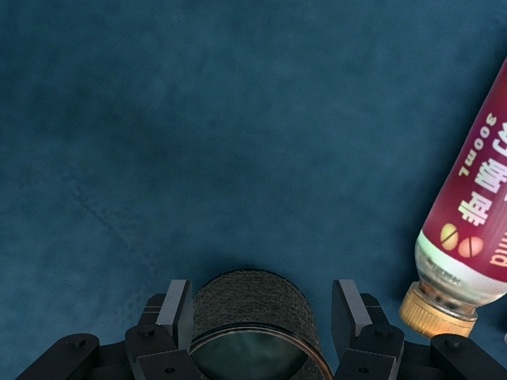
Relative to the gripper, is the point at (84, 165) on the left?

yes

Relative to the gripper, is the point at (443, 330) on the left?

no

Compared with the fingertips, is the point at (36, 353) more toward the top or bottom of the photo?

bottom

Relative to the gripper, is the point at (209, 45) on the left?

yes

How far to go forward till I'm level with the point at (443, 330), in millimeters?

106 mm

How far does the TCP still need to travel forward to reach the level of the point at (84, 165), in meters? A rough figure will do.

0.15 m

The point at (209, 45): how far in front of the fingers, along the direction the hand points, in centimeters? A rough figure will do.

16 cm

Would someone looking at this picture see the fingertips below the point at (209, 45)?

yes

